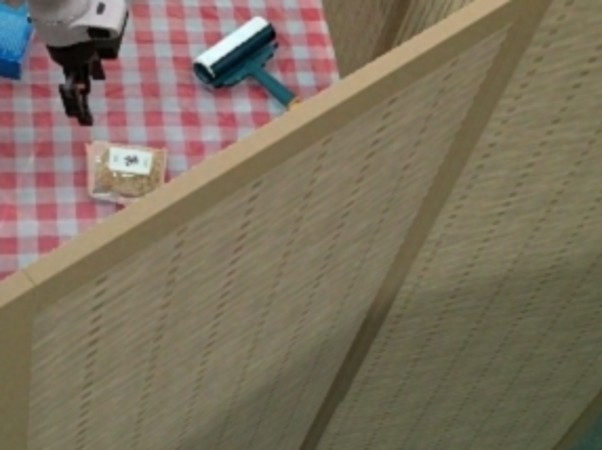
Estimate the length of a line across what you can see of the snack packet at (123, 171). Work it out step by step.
Physical size ≈ 9.4 cm
Opposite edges: (120, 203), (127, 145)
Size in pixels = √((127 − 120)² + (203 − 145)²) = 58 px
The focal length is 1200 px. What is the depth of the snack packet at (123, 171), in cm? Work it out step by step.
Depth = focal length × physical size / size in pixels = 1200 × 9.4 / 58 = 194.5 cm
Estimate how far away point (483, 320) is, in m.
1.443
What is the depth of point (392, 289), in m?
1.283
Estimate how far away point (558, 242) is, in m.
1.327
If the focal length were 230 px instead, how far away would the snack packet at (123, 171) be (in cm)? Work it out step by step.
Depth = focal length × physical size / size in pixels = 230 × 9.4 / 58 = 37.3 cm
